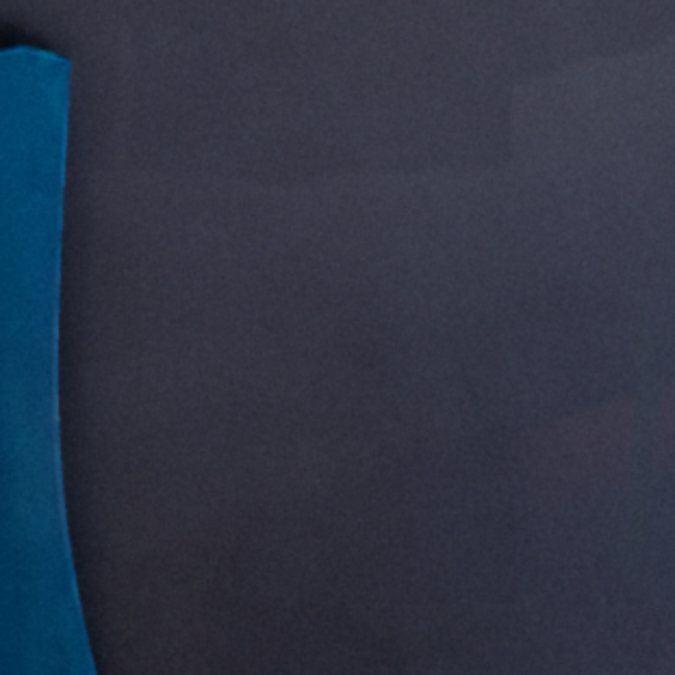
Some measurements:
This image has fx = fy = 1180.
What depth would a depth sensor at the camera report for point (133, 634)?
Point (133, 634) appears at a camera distance of 230 millimeters.

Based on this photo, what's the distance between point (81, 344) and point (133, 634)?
Measured in 3D, the distance from point (81, 344) to point (133, 634) is 61 millimeters.

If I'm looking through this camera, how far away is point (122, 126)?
The picture puts point (122, 126) at a depth of 192 millimeters.

